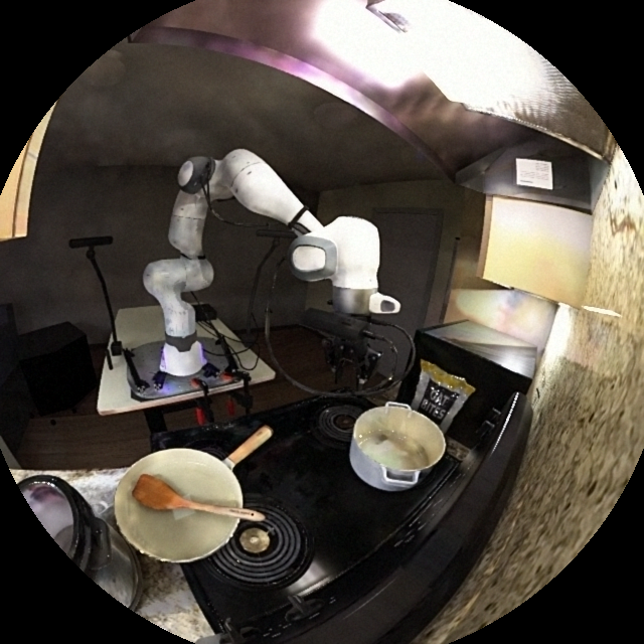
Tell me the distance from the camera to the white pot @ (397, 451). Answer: 57.4 centimeters
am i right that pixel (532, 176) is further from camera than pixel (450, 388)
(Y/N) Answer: N
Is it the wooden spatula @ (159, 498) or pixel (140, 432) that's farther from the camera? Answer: pixel (140, 432)
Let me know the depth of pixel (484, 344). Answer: 76.6 centimeters
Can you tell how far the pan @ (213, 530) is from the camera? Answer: 29.1 centimeters
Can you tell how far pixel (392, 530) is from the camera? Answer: 36.2 centimeters
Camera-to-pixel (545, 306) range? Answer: 83.6 centimeters
